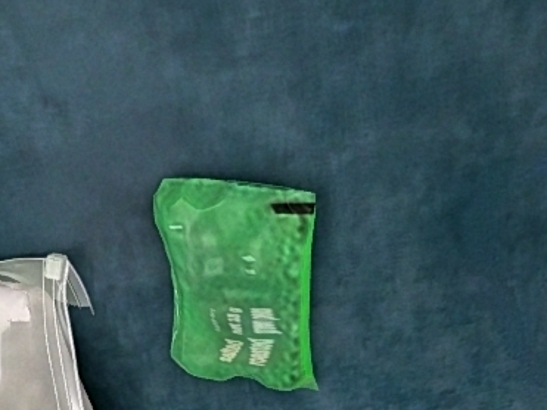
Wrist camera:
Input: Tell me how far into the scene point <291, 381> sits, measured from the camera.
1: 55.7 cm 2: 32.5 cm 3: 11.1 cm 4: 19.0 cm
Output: 4
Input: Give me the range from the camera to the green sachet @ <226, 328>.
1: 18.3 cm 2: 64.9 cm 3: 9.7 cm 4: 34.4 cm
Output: 1
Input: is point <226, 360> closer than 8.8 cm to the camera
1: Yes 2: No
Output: 2
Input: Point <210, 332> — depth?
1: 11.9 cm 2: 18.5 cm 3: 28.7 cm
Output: 2
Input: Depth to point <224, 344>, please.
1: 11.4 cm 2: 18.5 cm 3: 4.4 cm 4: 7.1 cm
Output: 2
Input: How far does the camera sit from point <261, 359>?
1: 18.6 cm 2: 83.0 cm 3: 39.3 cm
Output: 1
